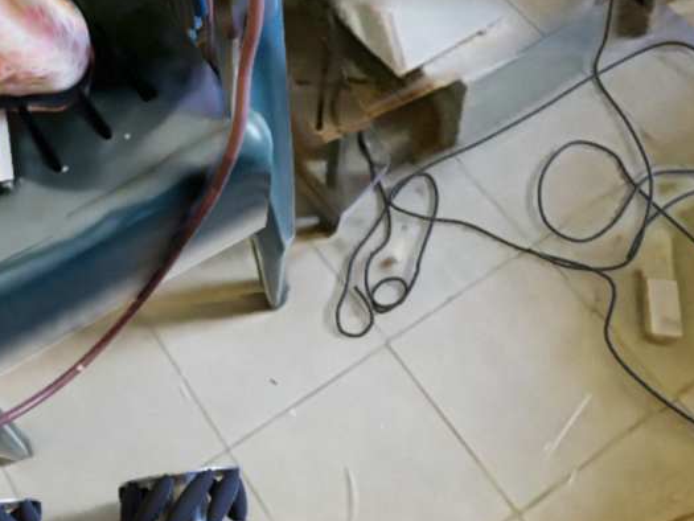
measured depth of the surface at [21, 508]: 89.2 cm
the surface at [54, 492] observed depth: 103.9 cm
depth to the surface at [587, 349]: 127.0 cm
